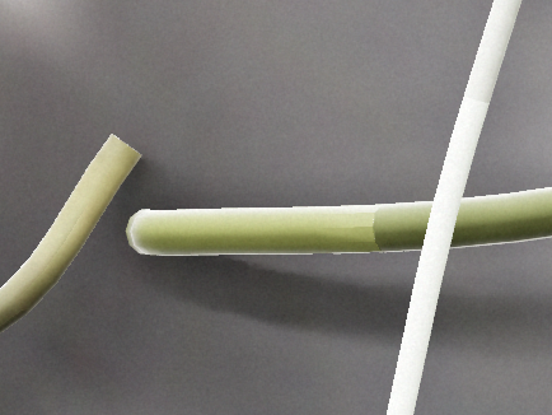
Prompt: how far is it pixel x=466, y=117 to pixel x=411, y=232
[centimeters] No need to be exact.
Response: 6

Prompt: How far is pixel x=107, y=196 from where the picture was taken? [centimeters] No need to be exact.
Response: 51

Prompt: Need depth of the olive green cable at x=400, y=232 from the camera. [centimeters] No need to be exact.
Response: 47

Prompt: How far is the white cable at x=503, y=3 from where the picture was taken? [centimeters] No need to be exact.
Response: 41

Prompt: Please compute the straight-line distance between the olive green cable at x=400, y=232 and the white cable at x=503, y=3. [centimeters] No need to be exact.
Response: 7

Prompt: Camera-to-pixel x=476, y=13 range? [centimeters] No need to be exact.
Response: 49

Prompt: What's the depth of pixel x=411, y=232 in this frame? [centimeters] No need to be exact.
Response: 47

Prompt: Tell me the distance between the camera and pixel x=199, y=219. [centimeters] No need to be exact.
Response: 49

